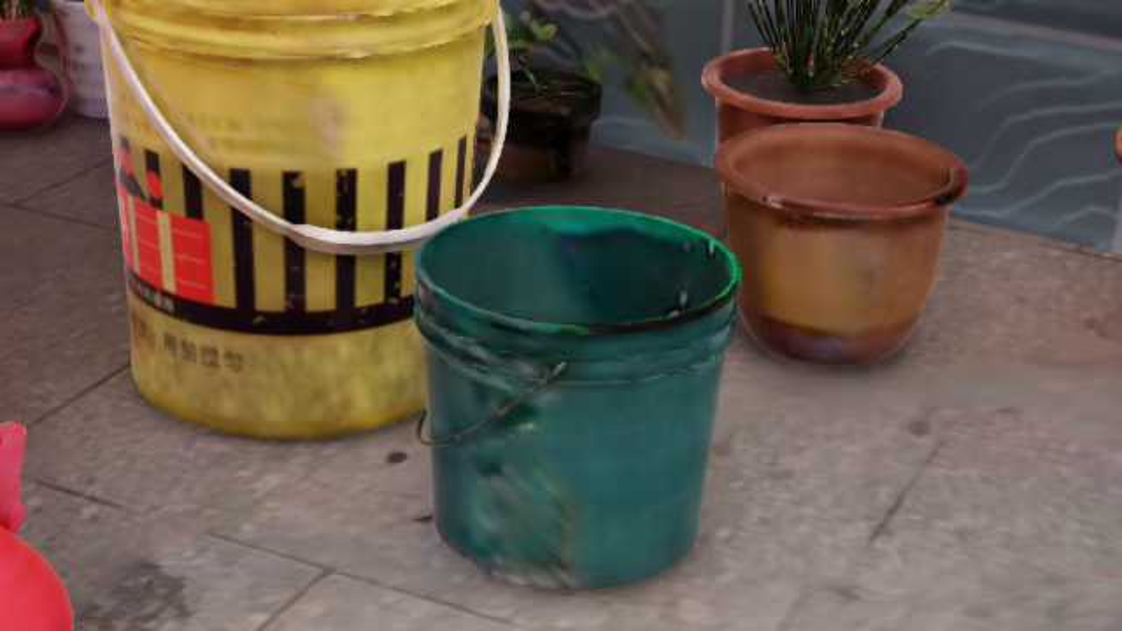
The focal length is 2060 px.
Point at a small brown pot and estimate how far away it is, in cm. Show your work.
Location: (873, 211)
Edges: (727, 243), (942, 243)
Size in the image = 942 - 727 = 215 px
True size ≈ 17.0 cm
Distance = focal length * true size / size in the image = 2060 * 17.0 / 215 = 162.9 cm
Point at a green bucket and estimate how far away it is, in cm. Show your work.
Location: (635, 339)
Edges: (426, 398), (718, 398)
Size in the image = 718 - 426 = 292 px
True size ≈ 19.0 cm
Distance = focal length * true size / size in the image = 2060 * 19.0 / 292 = 134.0 cm
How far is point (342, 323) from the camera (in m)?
1.49
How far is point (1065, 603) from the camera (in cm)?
134.6
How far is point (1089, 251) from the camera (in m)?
1.90
